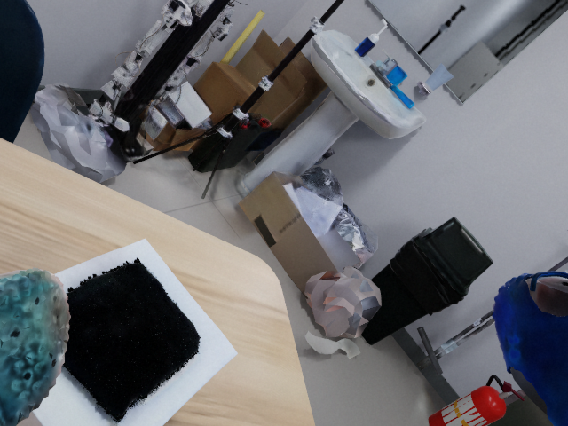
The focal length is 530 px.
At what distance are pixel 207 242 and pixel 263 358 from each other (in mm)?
145

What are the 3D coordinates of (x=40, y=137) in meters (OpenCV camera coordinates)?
(-0.761, -0.237, 1.634)

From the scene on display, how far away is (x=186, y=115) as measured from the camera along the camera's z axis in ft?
6.59

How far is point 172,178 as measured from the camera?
6.615 feet

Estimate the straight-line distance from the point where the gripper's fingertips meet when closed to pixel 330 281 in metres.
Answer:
1.90

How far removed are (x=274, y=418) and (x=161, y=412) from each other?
204 mm

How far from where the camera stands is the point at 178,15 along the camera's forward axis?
159.9 cm

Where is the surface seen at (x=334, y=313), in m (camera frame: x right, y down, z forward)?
(0.190, 0.383, 2.006)

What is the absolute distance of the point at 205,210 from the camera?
6.676 ft

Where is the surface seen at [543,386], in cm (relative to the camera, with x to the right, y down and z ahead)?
(5.0, 3.3, 10.2)

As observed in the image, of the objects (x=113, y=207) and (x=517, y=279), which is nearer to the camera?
(x=517, y=279)

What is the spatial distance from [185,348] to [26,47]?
0.37 meters

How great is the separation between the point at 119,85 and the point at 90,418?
160.9 centimetres

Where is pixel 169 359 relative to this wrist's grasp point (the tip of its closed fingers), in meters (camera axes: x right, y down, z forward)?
(-0.070, 0.076, 0.203)

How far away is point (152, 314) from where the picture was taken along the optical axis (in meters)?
0.34

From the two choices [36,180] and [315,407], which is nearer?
[36,180]

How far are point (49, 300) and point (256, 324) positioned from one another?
1.538 ft

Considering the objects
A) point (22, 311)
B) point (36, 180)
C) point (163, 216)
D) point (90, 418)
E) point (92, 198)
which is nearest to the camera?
point (22, 311)

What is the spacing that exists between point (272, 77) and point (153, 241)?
1317mm

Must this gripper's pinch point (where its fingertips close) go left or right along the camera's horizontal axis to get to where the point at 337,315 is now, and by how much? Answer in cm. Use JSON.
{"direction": "right", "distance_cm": 20.4}

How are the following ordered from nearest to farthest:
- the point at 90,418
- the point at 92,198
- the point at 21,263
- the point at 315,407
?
the point at 90,418
the point at 21,263
the point at 92,198
the point at 315,407

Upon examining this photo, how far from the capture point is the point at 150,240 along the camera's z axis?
0.53 metres

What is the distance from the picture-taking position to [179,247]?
1.815ft

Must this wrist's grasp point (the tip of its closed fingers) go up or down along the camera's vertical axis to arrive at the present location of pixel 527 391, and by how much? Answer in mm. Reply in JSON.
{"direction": "down", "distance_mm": 21}

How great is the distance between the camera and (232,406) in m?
0.46

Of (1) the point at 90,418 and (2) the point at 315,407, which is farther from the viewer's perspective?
(2) the point at 315,407

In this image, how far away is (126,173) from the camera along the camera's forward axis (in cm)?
182.9
